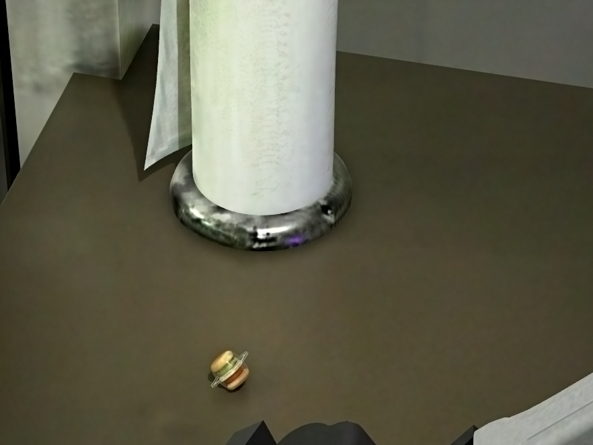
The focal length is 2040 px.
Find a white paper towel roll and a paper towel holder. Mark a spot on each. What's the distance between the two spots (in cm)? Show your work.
White paper towel roll: at (234, 71), depth ≈ 182.8 cm
Paper towel holder: at (233, 236), depth ≈ 192.7 cm
Difference in the image plane ≈ 14.7 cm
Depth difference = 192.7 − 182.8 = 9.9 cm
Total distance = √(difference in the image plane² + depth difference²) = √(14.7² + 9.9²) = 17.7 cm
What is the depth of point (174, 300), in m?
1.876
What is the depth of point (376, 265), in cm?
192.2
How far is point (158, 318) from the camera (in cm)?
185.7
